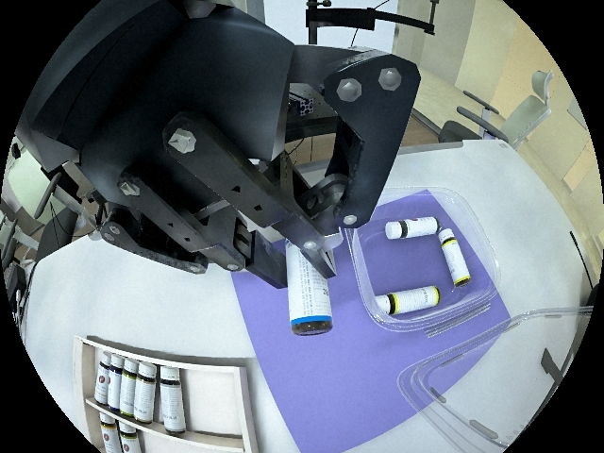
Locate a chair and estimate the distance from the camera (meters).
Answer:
(513, 124), 0.723 meters

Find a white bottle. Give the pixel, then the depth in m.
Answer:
(144,392), 0.127 m

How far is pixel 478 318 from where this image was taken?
18.3 centimetres

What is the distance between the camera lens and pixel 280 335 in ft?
0.64

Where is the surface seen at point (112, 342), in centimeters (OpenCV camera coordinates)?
(-26.2, 16.0, 17.0)

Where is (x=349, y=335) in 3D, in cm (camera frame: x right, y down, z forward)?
(4.9, 11.3, 19.2)

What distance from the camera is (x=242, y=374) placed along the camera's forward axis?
0.510ft

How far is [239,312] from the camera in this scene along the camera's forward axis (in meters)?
0.21

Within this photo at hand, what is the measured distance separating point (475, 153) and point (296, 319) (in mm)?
595

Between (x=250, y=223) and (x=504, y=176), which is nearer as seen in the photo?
(x=250, y=223)

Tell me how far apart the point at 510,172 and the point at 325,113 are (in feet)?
1.78

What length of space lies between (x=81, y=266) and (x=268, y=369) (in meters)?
0.40

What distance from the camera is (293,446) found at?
0.407ft

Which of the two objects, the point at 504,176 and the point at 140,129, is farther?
the point at 504,176

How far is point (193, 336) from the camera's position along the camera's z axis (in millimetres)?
191

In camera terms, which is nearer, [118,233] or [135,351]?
[118,233]

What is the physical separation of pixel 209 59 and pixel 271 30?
14mm

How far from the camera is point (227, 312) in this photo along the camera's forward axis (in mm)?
209

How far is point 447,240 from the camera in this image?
0.23 meters
